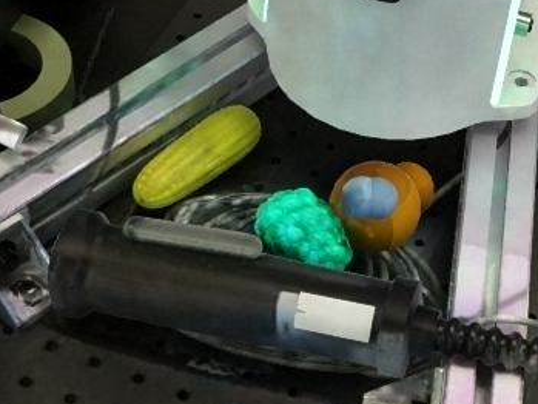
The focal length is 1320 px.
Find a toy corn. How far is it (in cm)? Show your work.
Pixel: (159, 181)
Edges: (181, 137), (210, 178)
Span in the image = √((210 − 181)² + (178 − 137)²) = 50 px
Physical span ≈ 2.9 cm
Distance = focal length × physical span / span in the image = 1320 × 2.9 / 50 = 76.6 cm
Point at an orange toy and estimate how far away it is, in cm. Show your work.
Pixel: (372, 222)
Edges: (381, 161), (381, 250)
Span in the image = 250 − 161 = 89 px
Physical span ≈ 5.0 cm
Distance = focal length × physical span / span in the image = 1320 × 5.0 / 89 = 74.2 cm
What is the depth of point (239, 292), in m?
0.662
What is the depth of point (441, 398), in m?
0.650
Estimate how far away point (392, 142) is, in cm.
82.2
